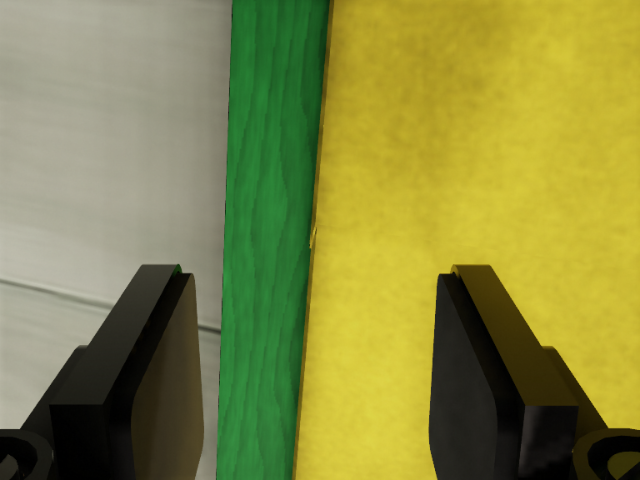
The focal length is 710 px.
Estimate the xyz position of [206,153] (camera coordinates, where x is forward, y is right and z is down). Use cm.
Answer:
(22.2, -3.6, -2.7)

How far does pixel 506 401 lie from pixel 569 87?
7.0 cm

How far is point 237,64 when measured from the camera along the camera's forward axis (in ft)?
0.45

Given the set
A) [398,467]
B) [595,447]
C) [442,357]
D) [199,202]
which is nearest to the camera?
[595,447]

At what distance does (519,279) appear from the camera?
0.435ft

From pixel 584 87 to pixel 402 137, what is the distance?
32 mm

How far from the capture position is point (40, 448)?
64 millimetres

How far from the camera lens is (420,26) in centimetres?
12.3

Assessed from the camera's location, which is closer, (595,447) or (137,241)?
(595,447)

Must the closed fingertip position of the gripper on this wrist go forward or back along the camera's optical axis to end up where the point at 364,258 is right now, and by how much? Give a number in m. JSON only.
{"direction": "forward", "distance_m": 0.028}

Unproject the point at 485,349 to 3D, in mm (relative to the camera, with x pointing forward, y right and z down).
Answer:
(79, 18, 12)

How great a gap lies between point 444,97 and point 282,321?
5.8 centimetres

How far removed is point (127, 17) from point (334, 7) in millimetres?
110

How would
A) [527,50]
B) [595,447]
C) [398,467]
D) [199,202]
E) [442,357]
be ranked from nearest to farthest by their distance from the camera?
[595,447]
[442,357]
[527,50]
[398,467]
[199,202]

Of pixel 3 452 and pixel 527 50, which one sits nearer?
pixel 3 452

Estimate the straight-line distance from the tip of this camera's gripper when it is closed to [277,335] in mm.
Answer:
44

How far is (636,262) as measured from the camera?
0.418 feet

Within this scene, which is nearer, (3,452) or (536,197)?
(3,452)

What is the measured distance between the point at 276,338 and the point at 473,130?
0.06 metres

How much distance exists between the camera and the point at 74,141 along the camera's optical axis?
0.23 meters

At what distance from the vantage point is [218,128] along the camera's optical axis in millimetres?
218

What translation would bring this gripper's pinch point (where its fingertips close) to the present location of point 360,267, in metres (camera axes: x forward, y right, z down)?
(0.029, 0.009, -0.012)

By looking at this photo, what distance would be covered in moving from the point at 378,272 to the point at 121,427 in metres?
0.08

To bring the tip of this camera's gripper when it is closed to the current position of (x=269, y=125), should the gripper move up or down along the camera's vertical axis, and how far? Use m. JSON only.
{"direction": "up", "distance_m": 0.040}

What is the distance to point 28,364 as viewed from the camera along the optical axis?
26.1 cm

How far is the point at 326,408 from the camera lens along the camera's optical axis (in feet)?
0.49

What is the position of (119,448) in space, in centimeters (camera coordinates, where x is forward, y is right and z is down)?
(6.9, -2.0, 2.0)
